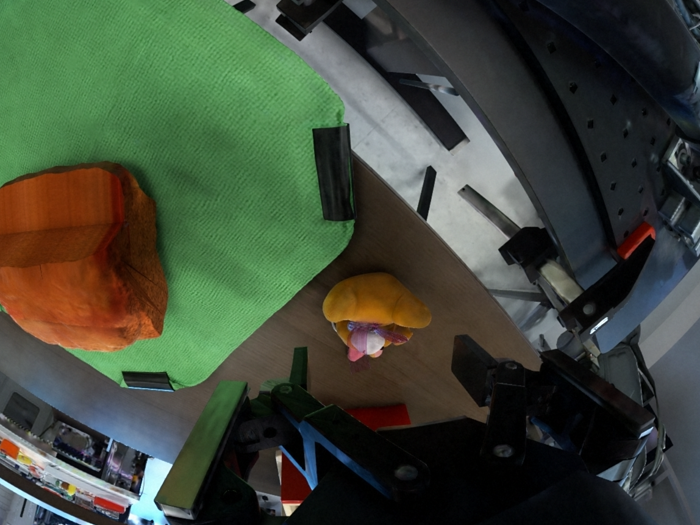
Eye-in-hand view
Tell me the end-effector-frame translation to the orange plush toy at [375, 316]. Measure in inches. -> left: 0.0, up: 0.6, forward: 0.6
Quick check: fingertips to the surface at [375, 355], along the approach axis, how far, in inches? Number only. -> 2.2
How much approach distance remains between the fingertips and the surface at [302, 189], in inches? Number only. -> 0.4
What offset, measured in the gripper's frame, separates the fingertips from the surface at [292, 318], in inches? -> left: 1.9, up: 0.1, forward: 2.0
